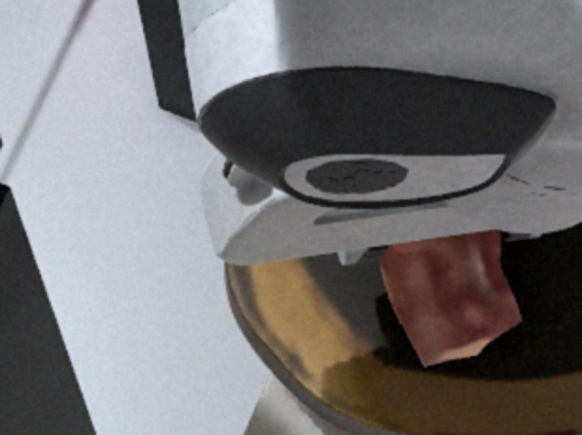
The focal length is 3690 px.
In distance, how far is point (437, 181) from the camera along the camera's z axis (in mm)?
1172

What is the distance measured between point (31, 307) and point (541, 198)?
0.422 metres

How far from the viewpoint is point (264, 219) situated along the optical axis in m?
1.279

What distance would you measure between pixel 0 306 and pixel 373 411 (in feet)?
0.695

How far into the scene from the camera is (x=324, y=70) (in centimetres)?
112.5

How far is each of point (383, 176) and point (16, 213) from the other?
0.376 metres

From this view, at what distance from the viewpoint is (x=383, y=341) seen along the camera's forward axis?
1416 millimetres

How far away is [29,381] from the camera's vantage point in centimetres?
166.7

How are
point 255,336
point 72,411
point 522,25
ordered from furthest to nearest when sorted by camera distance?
point 72,411 → point 255,336 → point 522,25

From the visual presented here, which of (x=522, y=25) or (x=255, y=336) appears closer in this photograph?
(x=522, y=25)

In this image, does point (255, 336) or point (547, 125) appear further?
point (255, 336)

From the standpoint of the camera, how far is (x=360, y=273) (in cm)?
142.4

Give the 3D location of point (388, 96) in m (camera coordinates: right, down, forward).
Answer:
(0.030, -0.037, 1.130)

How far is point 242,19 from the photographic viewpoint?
1137 mm

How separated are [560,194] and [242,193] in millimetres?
117

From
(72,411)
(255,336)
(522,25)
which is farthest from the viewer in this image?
(72,411)

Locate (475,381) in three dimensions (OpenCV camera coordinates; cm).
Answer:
(7.1, 6.3, 141.0)

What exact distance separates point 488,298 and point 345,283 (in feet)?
0.206

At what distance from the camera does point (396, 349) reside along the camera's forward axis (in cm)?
141.5

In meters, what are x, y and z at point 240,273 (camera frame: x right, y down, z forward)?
(-0.020, 0.022, 1.425)

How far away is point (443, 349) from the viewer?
137.7 centimetres

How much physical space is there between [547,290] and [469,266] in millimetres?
41
